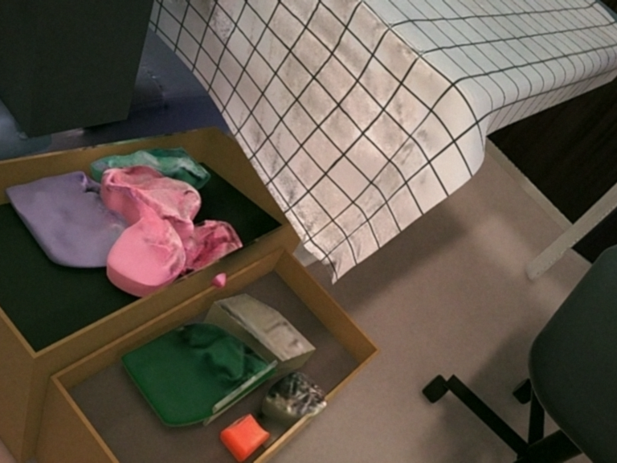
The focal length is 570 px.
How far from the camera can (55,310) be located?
726 millimetres

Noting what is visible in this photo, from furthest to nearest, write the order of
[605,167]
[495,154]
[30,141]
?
[495,154], [605,167], [30,141]

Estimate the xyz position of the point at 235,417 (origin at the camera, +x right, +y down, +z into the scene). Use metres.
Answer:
(-0.097, 0.250, 0.765)

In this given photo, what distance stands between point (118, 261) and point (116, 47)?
0.270 metres

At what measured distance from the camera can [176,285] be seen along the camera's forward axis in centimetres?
73.3

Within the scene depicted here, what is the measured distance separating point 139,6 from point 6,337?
0.413m

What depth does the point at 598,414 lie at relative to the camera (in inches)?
27.65

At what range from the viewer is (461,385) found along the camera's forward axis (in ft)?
3.689

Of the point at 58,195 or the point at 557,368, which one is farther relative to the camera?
the point at 58,195

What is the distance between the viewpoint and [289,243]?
0.950 meters

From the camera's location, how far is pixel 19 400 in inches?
27.54

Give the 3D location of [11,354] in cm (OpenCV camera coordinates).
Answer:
(-32.9, 13.6, 64.7)

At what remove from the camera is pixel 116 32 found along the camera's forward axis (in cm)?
70.7

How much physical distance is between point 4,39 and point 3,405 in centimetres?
46.1

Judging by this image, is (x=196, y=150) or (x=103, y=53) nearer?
(x=103, y=53)

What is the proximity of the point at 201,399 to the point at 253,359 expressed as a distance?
0.090 meters

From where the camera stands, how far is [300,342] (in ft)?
2.656

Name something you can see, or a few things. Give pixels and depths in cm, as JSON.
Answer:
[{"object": "dark green cloth", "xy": [190, 383], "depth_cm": 71.7}, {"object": "pink cloth", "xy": [132, 268], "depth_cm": 72.5}, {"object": "lilac cloth", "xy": [65, 198], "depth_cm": 79.6}, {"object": "orange sponge", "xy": [249, 439], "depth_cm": 71.7}]
